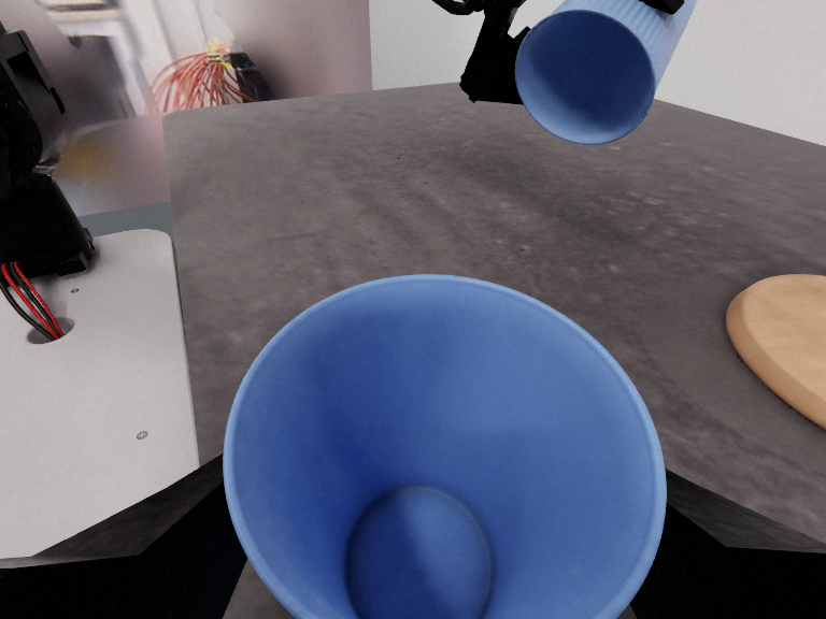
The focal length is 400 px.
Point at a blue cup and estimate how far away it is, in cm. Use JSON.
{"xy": [383, 461], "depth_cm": 15.9}
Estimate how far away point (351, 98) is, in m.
0.685
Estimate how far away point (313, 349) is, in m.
0.106
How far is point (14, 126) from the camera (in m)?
0.240
